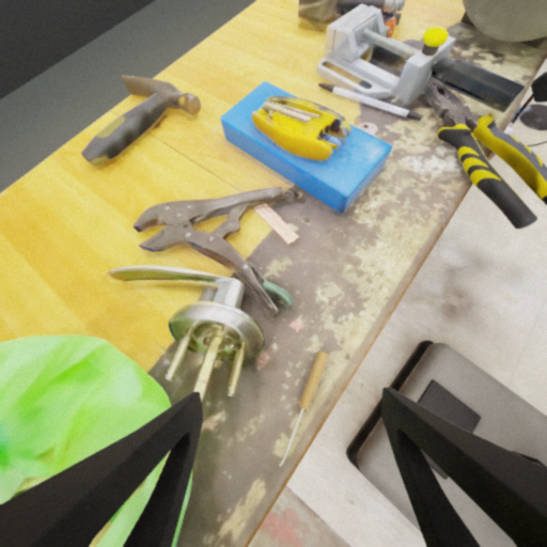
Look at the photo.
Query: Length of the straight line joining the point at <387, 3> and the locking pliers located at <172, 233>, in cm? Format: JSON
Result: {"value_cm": 40.0}
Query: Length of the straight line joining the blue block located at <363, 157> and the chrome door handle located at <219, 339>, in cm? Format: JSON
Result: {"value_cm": 21.6}
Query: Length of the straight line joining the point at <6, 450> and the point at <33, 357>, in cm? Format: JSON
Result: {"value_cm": 6.4}
